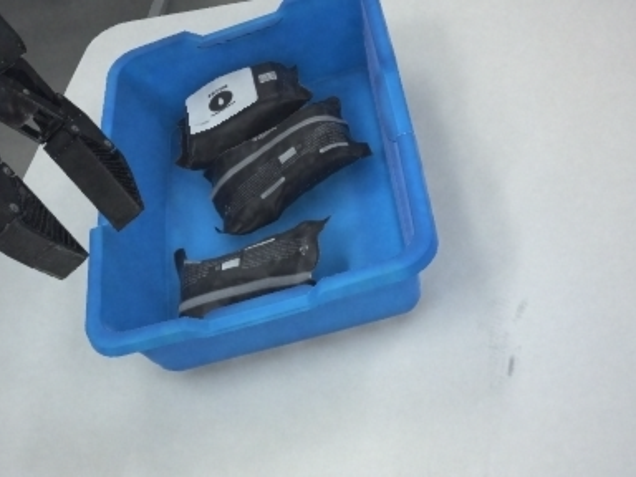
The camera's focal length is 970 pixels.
* **the black packet at [292, 171] distance from lens:** 745 millimeters.
* **lens-to-spot at [593, 128] distance:** 720 millimeters.
* **straight-line distance the black packet at [292, 171] to the spot at [280, 128]:** 48 millimeters.
* **the spot at [156, 14] vs the spot at [211, 315] farther:** The spot at [156, 14].
* **the spot at [101, 37] depth:** 1010 millimeters.
* **distance camera to the spot at [628, 250]:** 644 millimeters.
